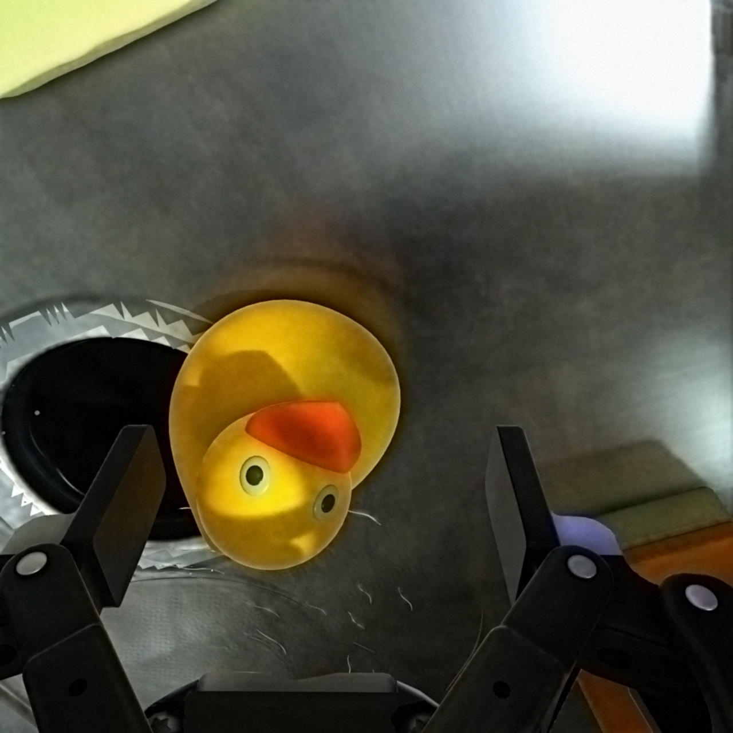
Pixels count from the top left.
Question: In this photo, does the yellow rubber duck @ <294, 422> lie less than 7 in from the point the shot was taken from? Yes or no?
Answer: yes

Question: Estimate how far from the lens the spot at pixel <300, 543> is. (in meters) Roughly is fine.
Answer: 0.12 m

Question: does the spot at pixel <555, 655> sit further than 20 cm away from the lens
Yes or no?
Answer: no

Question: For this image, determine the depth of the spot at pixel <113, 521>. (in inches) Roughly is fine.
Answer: 5 in

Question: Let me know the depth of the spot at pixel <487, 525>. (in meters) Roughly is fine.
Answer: 0.21 m

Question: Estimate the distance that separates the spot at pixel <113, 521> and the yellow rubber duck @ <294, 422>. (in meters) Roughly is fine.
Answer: 0.04 m

